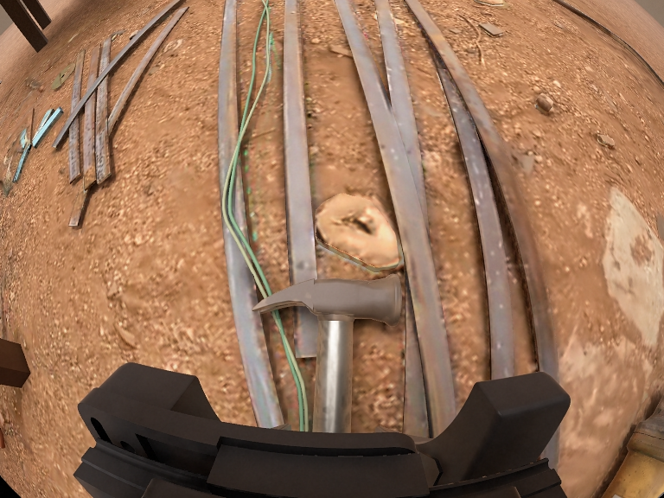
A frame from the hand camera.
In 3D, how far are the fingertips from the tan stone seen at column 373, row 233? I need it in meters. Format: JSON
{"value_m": 0.124}

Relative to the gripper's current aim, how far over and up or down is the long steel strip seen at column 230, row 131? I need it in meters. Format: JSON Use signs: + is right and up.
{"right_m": -0.088, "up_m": 0.172}

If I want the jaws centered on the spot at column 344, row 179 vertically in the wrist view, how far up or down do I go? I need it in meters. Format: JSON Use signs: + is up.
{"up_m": 0.129}

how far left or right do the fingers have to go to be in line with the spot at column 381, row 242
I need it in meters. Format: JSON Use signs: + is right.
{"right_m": 0.030}

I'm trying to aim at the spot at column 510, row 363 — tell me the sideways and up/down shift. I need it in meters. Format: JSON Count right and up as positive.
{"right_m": 0.120, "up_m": 0.015}

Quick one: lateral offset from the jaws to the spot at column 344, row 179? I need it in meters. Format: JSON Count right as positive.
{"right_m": 0.006}

